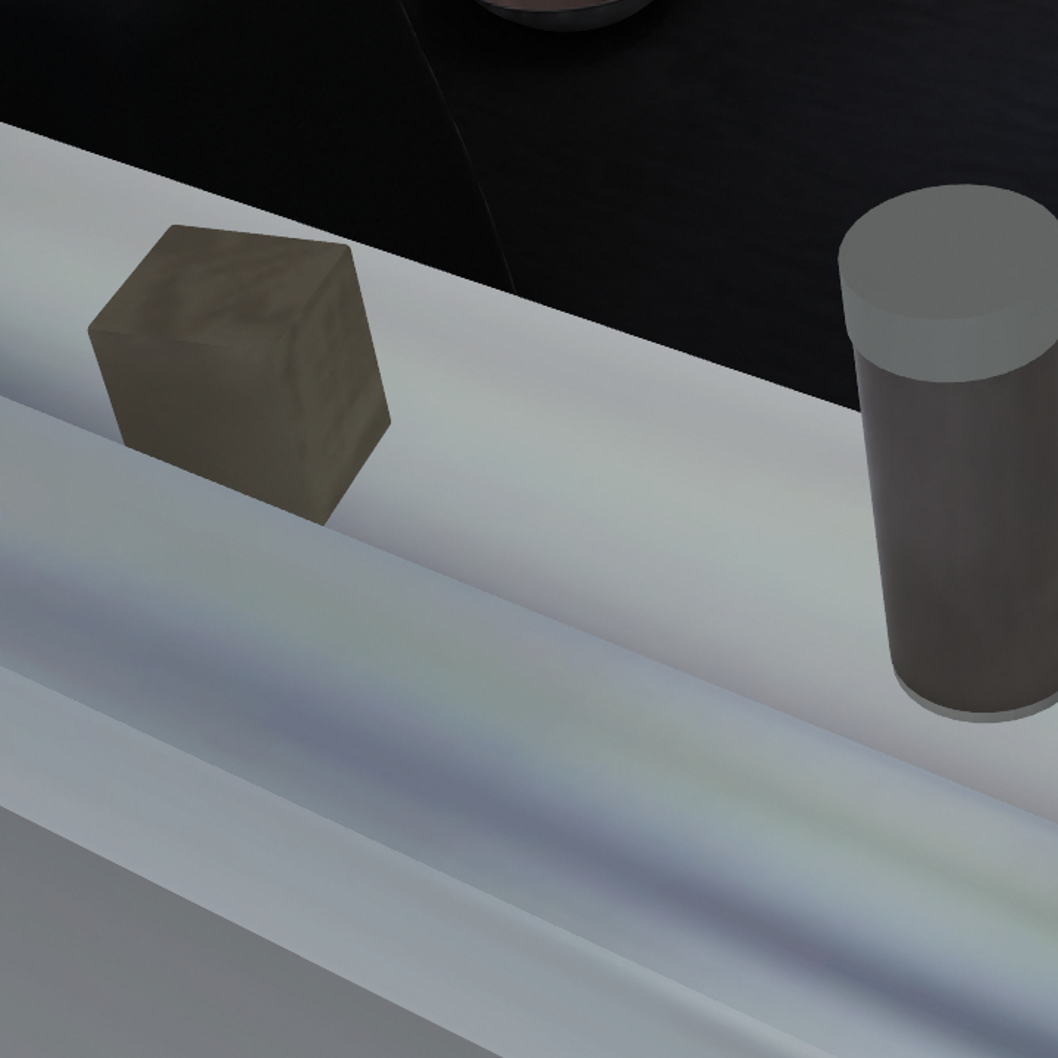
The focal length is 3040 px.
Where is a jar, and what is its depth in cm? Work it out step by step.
Location: (983, 614)
Edges: (948, 185), (981, 722)
Span in the image = sqrt((981 - 948)^2 + (722 - 185)^2) = 538 px
True span: about 12.3 cm
Depth = focal length * true span / span in the image = 3040 * 12.3 / 538 = 69.5 cm
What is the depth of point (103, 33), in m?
1.276
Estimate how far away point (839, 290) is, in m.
1.590
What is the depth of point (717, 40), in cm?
178.9
